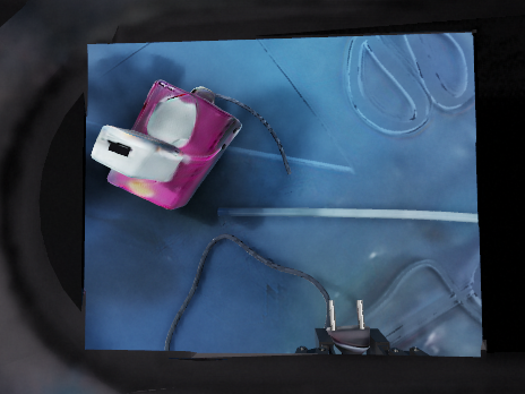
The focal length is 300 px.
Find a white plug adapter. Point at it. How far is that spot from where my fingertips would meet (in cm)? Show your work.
Where the fingertips would meet: pixel (347, 344), depth ~ 18.7 cm
White plug adapter: pixel (145, 159), depth ~ 19.1 cm
Ahead = object depth - fingertip depth = 19.1 - 18.7 = 0.4 cm
Right of the fingertips ~ -12.7 cm
Down from the fingertips ~ -11.5 cm
Distance = sqrt(ahead**2 + right**2 + down**2) = sqrt(0.4**2 + (-12.7)**2 + (-11.5)**2) = 17.1 cm
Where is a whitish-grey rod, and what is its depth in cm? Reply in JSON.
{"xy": [444, 217], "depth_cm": 25.0}
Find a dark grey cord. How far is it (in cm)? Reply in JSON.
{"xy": [243, 246], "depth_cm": 25.8}
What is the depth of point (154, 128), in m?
0.25
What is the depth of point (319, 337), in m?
0.17
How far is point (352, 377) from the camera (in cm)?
1.8
